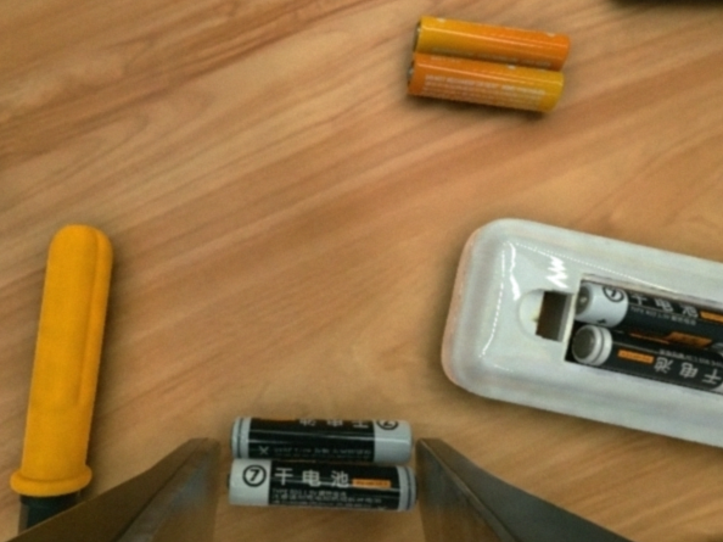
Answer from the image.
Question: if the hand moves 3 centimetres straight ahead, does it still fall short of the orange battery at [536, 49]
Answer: No.

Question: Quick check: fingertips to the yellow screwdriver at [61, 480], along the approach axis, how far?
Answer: 1.0 centimetres.

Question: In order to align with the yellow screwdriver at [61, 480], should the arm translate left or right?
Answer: Left.

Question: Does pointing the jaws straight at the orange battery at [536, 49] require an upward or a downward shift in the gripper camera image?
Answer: Up.

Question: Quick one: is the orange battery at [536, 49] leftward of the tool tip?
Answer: No.

